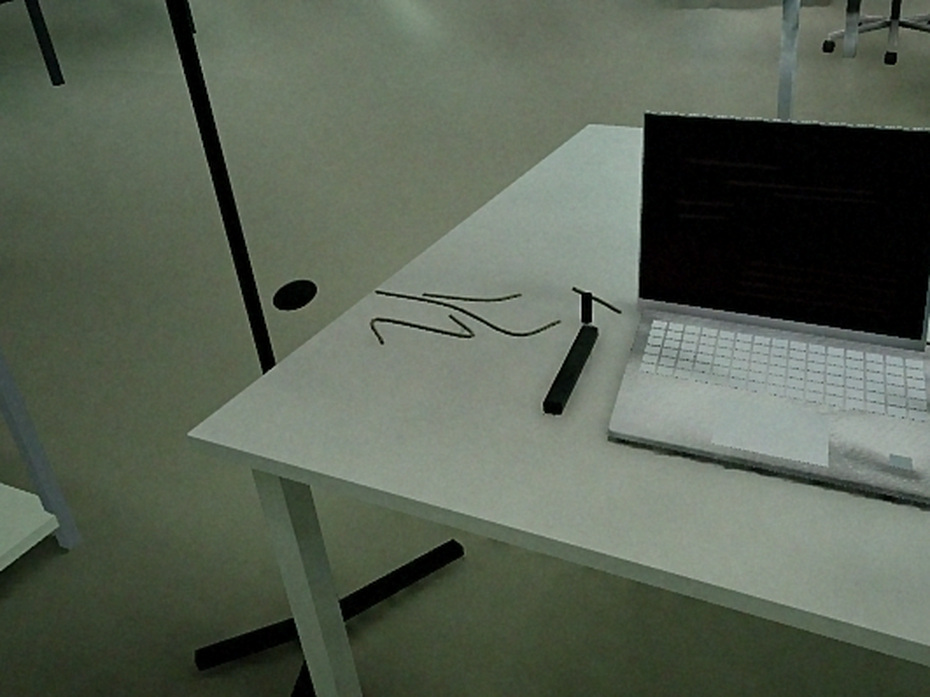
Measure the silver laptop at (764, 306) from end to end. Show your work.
True span ~ 37.3 cm
Opposite edges: (637, 298), (929, 317)
Span in the image = sqrt((929 - 637)**2 + (317 - 298)**2) = 293 px
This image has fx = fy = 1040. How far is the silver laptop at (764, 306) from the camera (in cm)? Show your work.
Distance from the camera = focal length * true span / span in the image = 1040 * 37.3 / 293 = 132.4 cm
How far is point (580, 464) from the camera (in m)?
1.171
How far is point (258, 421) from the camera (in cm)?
131.9
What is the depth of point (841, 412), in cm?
117.9
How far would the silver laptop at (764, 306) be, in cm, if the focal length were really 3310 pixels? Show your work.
Distance from the camera = focal length * true span / span in the image = 3310 * 37.3 / 293 = 421.4 cm
